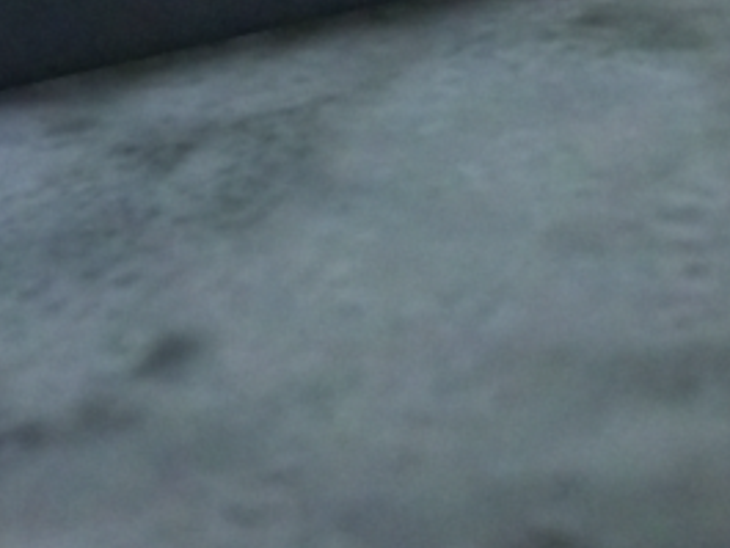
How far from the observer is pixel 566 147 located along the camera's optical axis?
4.34 inches

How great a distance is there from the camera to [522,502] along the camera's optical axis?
7.7 cm

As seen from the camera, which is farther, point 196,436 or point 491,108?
point 491,108

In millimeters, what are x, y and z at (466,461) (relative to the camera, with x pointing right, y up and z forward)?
(7, -12, 81)

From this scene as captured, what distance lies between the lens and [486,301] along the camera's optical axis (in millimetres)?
94

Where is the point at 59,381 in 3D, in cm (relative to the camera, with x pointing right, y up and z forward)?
(-2.2, -0.8, 9.3)

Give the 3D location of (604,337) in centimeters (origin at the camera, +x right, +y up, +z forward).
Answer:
(1.7, -0.4, 8.9)

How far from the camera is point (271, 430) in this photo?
86 millimetres

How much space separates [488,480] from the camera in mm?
79

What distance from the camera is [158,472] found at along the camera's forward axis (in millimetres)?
84

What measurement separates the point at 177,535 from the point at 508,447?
21 mm

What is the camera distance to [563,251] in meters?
0.10

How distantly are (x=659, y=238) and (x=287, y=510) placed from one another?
3.7 cm

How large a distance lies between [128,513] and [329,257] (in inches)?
1.12

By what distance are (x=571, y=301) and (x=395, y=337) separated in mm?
13

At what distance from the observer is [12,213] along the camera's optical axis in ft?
0.37

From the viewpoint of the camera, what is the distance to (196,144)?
0.12 meters

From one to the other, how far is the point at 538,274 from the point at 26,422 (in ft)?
0.13

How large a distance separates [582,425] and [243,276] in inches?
1.25
